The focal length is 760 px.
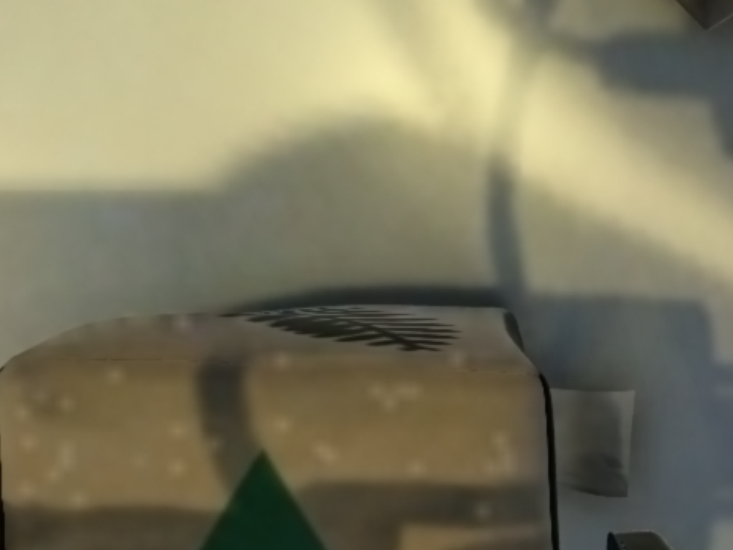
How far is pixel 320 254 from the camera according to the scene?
0.18 meters

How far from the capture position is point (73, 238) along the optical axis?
182mm

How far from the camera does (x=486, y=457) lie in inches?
3.95

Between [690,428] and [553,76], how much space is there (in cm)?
9.1

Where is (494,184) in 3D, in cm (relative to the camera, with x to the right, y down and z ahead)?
(3.1, -2.2, 17.8)

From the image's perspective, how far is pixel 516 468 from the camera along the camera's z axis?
10.1 cm

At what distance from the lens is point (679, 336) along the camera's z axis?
0.18m

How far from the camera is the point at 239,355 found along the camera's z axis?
10.7 cm

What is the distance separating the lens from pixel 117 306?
18.3cm

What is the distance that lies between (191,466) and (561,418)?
0.10 m

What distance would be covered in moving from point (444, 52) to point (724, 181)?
0.07 metres

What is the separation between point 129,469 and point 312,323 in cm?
3.8

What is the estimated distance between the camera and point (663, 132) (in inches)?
6.94

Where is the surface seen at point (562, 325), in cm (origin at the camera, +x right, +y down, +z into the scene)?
(4.8, 1.2, 18.0)

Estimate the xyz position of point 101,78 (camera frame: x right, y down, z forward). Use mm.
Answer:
(-62, -46, 180)

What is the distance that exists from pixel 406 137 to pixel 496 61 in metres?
0.03

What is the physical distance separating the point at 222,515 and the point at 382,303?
85mm

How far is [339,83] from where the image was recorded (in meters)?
0.18
